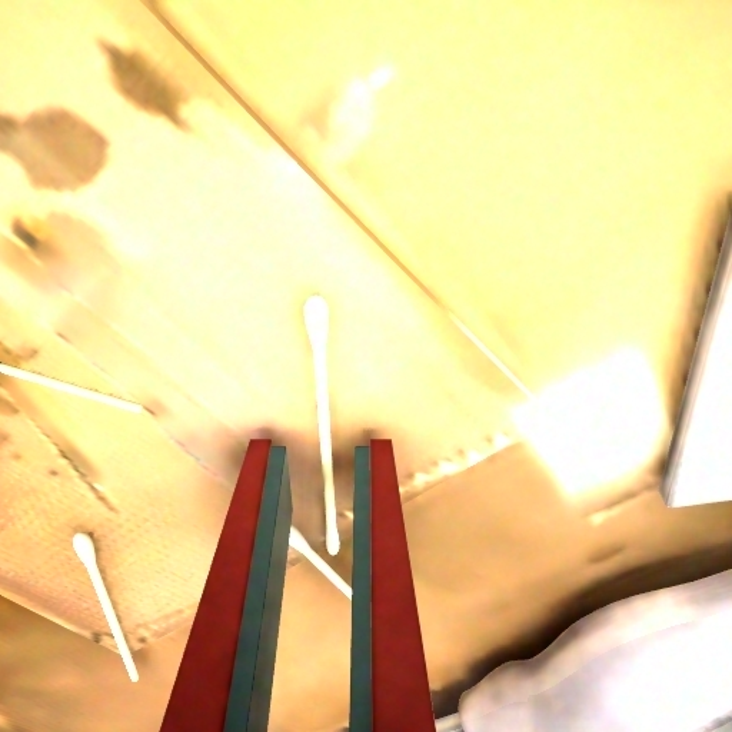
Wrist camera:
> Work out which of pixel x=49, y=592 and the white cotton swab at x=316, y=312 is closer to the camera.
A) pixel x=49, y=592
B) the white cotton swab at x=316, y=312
B) the white cotton swab at x=316, y=312
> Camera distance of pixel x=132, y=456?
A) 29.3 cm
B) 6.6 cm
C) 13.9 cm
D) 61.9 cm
C) 13.9 cm
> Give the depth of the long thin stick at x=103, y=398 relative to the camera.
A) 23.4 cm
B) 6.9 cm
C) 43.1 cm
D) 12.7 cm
D) 12.7 cm
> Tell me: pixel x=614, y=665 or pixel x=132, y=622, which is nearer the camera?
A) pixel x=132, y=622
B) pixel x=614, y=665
B) pixel x=614, y=665
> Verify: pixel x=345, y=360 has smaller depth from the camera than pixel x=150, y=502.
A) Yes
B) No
A) Yes
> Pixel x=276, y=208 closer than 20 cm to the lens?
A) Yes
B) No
A) Yes
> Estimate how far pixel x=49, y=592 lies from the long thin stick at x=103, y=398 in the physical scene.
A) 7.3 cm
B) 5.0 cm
A) 7.3 cm
